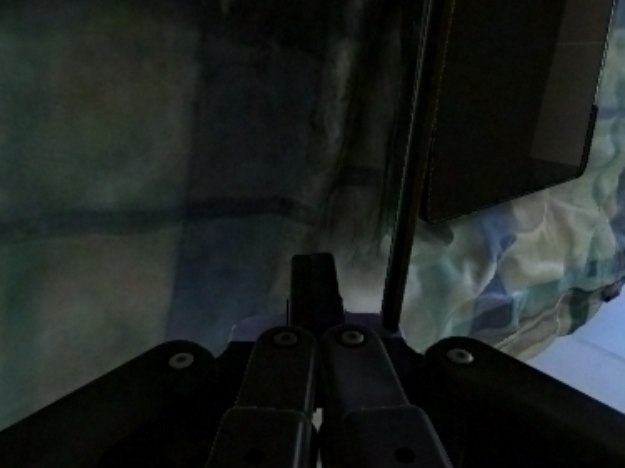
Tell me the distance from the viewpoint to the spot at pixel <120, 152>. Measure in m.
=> 0.189 m
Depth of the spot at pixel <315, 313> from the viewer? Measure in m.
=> 0.101 m
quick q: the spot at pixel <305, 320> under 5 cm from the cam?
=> No
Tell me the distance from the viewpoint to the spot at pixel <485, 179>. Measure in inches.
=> 14.4 in
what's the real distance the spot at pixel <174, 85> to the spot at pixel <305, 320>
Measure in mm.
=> 140 mm
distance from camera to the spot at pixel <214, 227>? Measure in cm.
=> 22.1 cm
